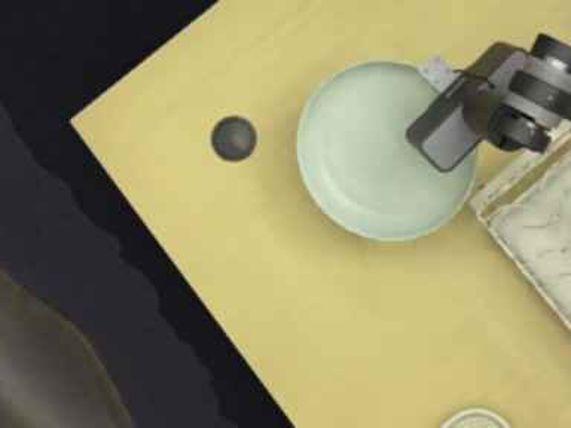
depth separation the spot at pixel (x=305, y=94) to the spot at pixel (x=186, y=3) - 0.79 m.
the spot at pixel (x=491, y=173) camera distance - 2.36 m.
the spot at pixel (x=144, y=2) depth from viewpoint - 3.20 m.
